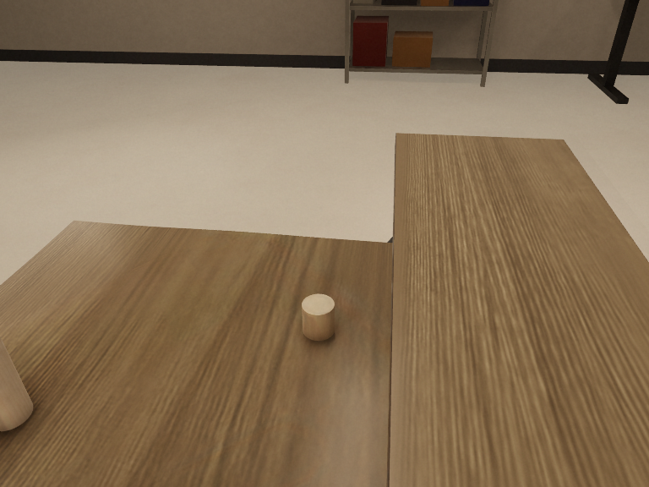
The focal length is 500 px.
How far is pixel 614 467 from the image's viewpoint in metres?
0.191

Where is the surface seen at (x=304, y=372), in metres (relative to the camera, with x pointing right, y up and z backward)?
(-0.016, -0.105, -0.405)

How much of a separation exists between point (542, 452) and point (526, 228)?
178 mm

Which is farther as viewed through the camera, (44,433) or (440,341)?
(44,433)

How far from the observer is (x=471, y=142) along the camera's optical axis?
471mm

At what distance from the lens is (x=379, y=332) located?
443 mm

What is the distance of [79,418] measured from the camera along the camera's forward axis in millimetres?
370

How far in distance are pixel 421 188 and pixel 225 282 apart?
228mm

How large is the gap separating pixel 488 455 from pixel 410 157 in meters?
0.295

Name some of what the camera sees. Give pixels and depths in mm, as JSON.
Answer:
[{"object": "short wooden cylinder", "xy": [312, 311], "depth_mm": 421}]

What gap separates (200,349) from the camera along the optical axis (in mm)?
428

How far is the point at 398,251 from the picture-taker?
1.042 ft

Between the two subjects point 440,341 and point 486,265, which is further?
point 486,265

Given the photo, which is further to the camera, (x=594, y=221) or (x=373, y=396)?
(x=373, y=396)

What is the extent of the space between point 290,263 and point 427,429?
0.342m

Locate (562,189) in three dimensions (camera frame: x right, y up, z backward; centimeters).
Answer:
(18.5, 4.2, -38.7)

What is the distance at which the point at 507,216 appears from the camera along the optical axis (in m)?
0.353

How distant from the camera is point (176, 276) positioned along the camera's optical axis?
20.35 inches
